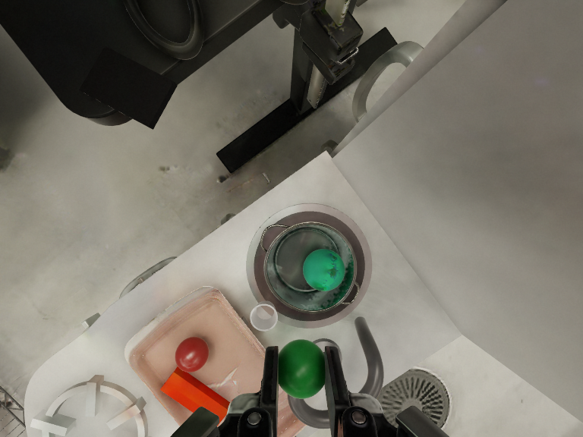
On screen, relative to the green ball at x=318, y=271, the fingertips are lower.
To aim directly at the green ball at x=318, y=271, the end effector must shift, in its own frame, down.
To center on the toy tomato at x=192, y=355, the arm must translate left.
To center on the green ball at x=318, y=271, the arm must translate right.
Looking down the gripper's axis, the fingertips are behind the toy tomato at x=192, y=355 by 16.4 centimetres.
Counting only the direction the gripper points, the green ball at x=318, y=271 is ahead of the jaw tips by 22.1 centimetres.
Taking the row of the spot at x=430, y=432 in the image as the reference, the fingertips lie above it.
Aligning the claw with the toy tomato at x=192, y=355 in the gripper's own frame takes 12.1 centimetres to the left and 12.8 centimetres down.
